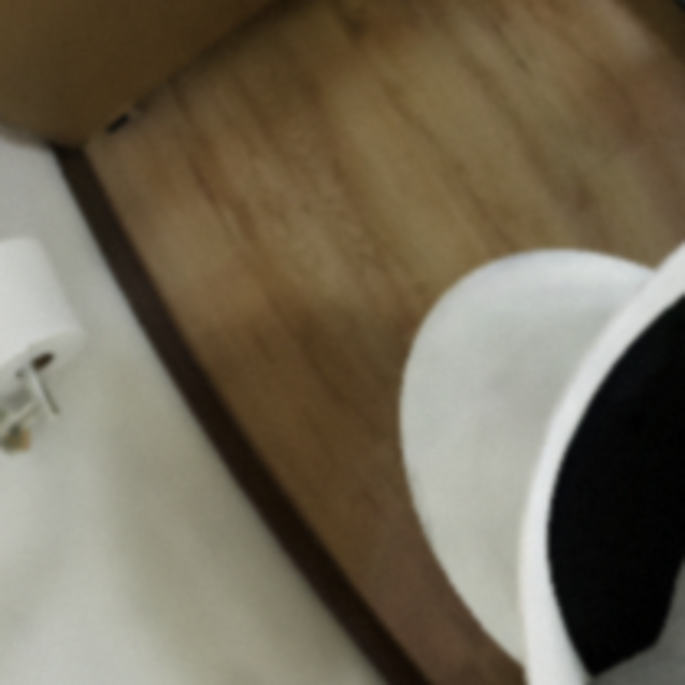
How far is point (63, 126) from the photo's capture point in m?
0.952

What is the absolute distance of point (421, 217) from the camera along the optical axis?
3.344 ft

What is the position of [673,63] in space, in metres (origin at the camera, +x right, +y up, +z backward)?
(0.478, 0.428, -0.918)

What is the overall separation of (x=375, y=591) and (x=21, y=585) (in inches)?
25.76

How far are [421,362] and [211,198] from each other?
613 mm

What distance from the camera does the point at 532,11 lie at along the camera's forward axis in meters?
0.962

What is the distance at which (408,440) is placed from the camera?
0.612 m

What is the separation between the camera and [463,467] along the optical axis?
0.597 metres

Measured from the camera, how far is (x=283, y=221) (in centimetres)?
106.7

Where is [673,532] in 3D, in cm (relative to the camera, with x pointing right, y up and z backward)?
(19.1, -11.5, -37.3)

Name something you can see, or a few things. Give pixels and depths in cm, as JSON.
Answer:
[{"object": "white toilet paper roll", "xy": [1, 293], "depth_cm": 58.8}]

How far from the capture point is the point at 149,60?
92.9 cm

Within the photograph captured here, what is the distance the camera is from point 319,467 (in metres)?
1.080
